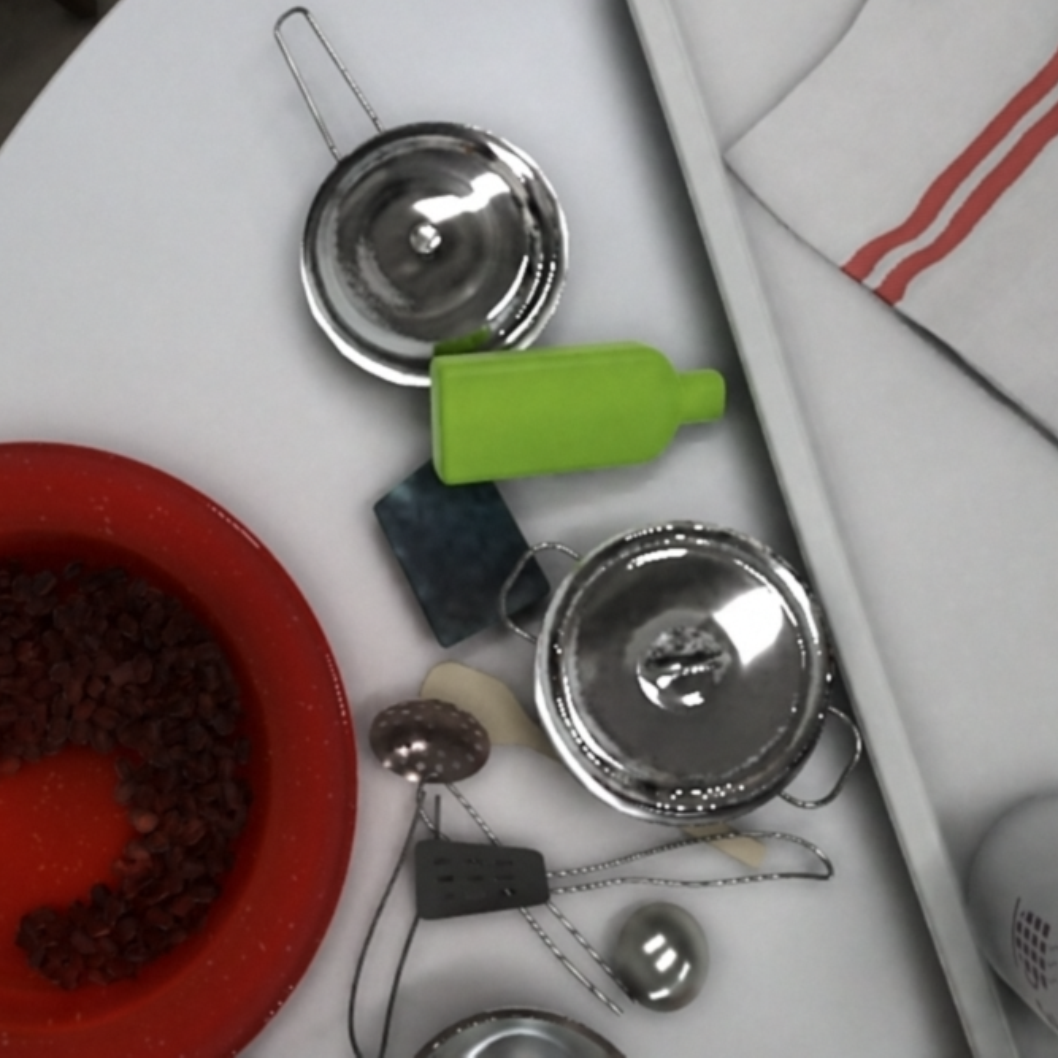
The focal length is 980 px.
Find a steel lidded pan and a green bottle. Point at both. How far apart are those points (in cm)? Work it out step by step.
Steel lidded pan: at (522, 340), depth ≈ 36.3 cm
Green bottle: at (565, 421), depth ≈ 35.2 cm
Difference across the image ≈ 3.3 cm
Depth difference = 36.3 − 35.2 = 1.1 cm
Distance = √(difference across the image² + depth difference²) = √(3.3² + 1.1²) = 3.5 cm
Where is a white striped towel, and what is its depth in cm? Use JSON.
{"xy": [1028, 100], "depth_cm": 37.0}
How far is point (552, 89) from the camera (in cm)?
39.5
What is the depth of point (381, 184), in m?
0.364
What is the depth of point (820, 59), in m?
0.380
